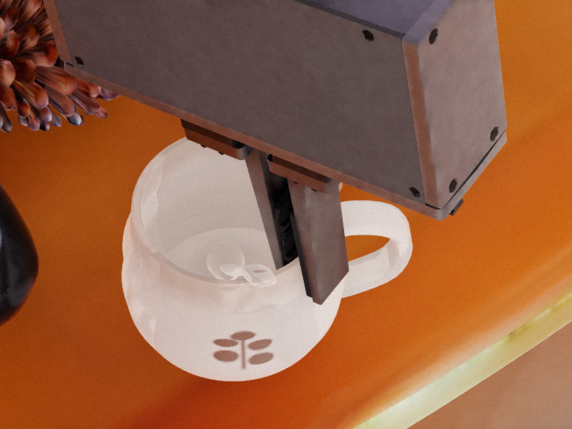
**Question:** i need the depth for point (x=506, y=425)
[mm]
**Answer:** 1232

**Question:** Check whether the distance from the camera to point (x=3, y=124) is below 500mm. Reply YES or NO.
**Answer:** NO.

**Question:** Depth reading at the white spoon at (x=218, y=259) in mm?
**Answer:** 942

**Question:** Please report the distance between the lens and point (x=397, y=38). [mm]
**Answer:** 715

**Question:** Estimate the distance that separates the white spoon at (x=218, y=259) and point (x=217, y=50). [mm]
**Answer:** 180

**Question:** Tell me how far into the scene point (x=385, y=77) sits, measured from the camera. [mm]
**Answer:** 732

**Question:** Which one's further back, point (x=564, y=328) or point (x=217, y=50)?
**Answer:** point (x=564, y=328)

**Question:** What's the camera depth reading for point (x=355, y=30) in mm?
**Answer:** 724

